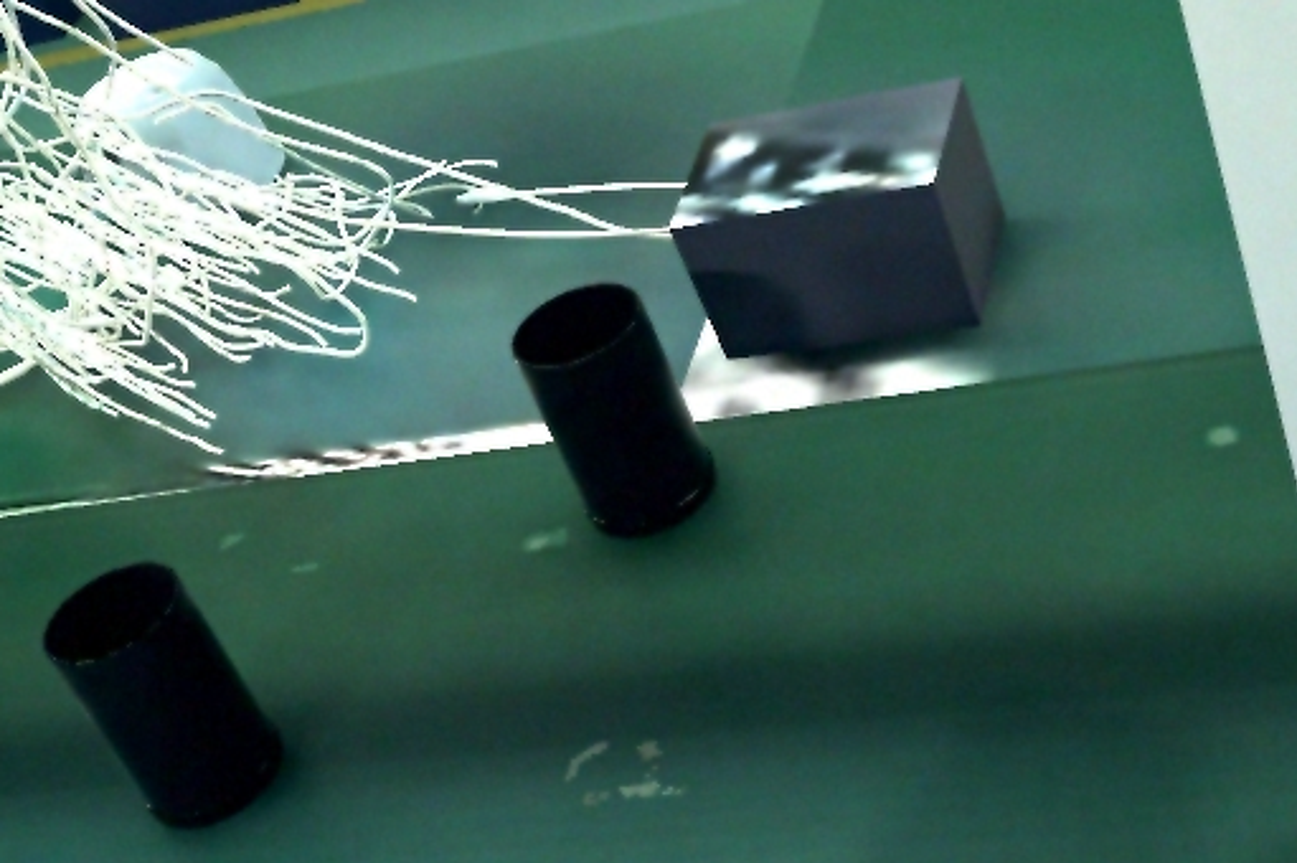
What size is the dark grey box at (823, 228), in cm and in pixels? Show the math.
Physical span ≈ 16.1 cm
Edges: (680, 255), (999, 196)
Span in pixels = √((999 − 680)² + (255 − 196)²) = 324 px
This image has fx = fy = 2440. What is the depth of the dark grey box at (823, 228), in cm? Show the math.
Distance from the camera = focal length × physical span ÷ span in pixels = 2440 × 16.1 ÷ 324 = 121.2 cm
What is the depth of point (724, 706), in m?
0.99
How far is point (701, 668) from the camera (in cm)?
100.9
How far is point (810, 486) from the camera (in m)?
1.08
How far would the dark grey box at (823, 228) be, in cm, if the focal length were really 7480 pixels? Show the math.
Distance from the camera = focal length × physical span ÷ span in pixels = 7480 × 16.1 ÷ 324 = 371.7 cm
